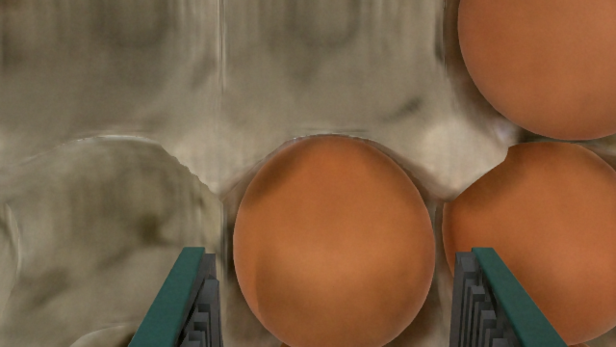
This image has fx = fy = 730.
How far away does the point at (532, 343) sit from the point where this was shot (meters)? Roughly 0.104 m from the viewpoint.
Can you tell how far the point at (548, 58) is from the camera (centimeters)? 13.6 cm or so.
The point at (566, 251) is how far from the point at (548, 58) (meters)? About 0.040 m apart.
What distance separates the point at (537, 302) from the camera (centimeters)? Roughly 15.1 cm.
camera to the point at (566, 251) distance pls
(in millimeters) The point at (566, 251) sits about 148 mm away.
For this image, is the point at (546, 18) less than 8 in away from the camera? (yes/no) Yes.
